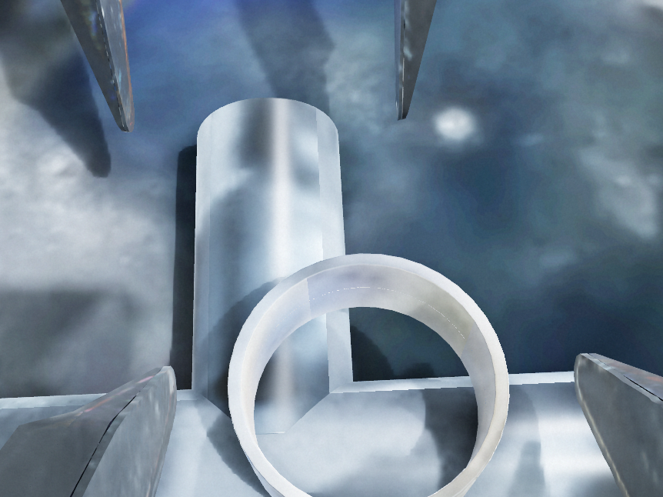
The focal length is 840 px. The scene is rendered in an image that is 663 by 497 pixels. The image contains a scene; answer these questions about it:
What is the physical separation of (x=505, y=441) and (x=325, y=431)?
0.031 metres

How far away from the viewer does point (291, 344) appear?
155 millimetres

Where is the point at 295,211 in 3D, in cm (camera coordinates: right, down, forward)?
(-0.7, -0.7, 16.8)

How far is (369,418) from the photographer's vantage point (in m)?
0.149

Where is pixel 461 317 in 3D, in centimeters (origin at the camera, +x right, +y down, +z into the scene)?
(2.1, 1.1, 14.0)

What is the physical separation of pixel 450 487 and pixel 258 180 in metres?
0.074

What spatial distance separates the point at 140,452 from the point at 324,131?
9.2 cm

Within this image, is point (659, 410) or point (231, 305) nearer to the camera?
point (659, 410)

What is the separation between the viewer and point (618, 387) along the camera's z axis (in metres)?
0.116

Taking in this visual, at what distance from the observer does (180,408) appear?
0.153 meters

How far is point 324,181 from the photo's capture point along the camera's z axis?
0.578 ft

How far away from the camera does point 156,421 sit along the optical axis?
0.120 m

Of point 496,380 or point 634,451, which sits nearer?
point 634,451

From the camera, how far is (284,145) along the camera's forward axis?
17.4 cm

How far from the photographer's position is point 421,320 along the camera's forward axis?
0.155 m

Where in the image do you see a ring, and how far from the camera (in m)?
(291, 308), 0.145 m

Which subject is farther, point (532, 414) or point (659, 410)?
point (532, 414)
